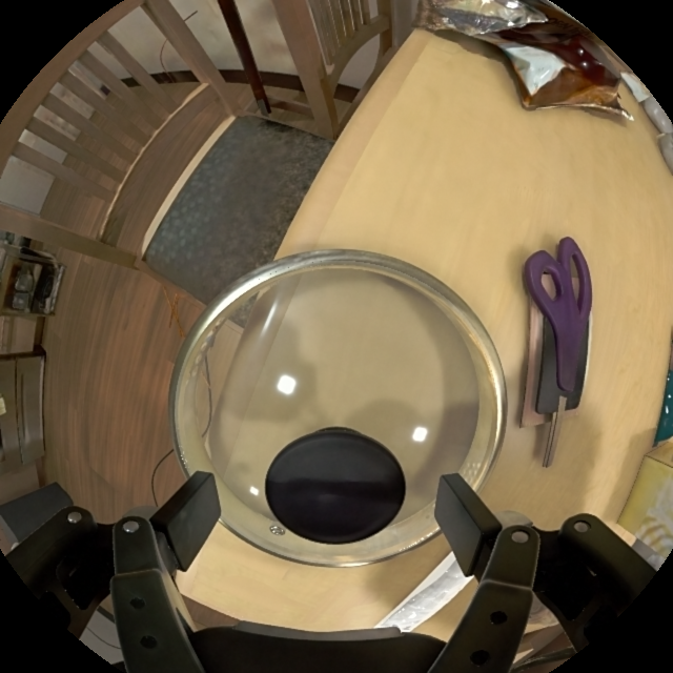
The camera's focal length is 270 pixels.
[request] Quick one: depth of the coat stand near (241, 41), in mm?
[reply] 414 mm
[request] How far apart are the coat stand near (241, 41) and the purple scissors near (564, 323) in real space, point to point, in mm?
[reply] 969 mm
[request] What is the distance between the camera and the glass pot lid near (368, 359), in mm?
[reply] 120 mm
